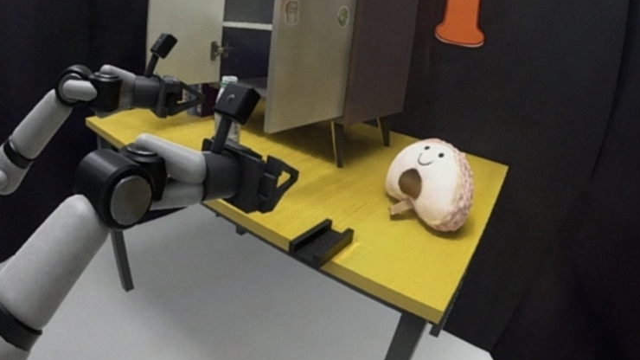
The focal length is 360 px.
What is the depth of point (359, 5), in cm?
73.5
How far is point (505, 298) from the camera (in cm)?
108.3
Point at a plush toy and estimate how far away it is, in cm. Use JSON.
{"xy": [437, 171], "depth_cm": 62.4}
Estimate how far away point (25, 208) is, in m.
1.274
